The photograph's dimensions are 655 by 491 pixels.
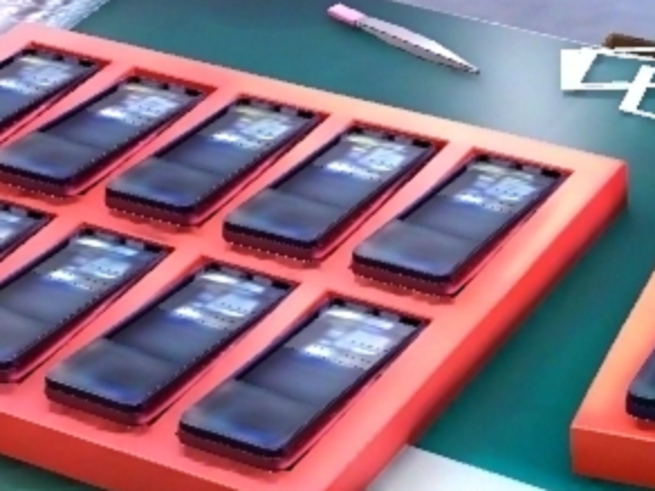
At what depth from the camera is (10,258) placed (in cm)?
109.3

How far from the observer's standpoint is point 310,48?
1.301 meters

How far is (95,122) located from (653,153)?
11.44 inches

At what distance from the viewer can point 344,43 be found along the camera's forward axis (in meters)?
1.302

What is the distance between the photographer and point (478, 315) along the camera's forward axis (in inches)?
40.12

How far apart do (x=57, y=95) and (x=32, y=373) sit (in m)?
0.234

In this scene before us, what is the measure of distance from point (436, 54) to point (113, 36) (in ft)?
0.637

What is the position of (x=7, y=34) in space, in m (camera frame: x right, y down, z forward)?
(-0.179, -0.118, 1.289)

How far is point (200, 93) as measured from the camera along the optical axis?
1216 mm

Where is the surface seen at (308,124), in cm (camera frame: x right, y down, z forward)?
(-1.0, -6.2, 117.4)

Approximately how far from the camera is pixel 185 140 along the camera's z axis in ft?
3.829

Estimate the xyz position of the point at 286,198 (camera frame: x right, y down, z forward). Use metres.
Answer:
(-0.020, -0.023, 1.096)

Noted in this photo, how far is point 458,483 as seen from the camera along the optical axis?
95.4 centimetres

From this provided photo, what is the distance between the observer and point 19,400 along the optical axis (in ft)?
3.270

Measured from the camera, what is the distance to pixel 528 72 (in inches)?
49.40
